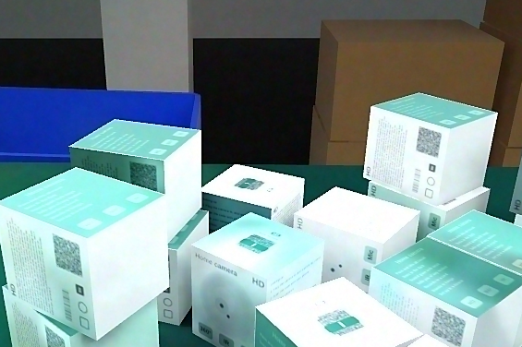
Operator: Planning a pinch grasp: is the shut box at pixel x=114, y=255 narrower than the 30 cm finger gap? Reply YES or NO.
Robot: YES
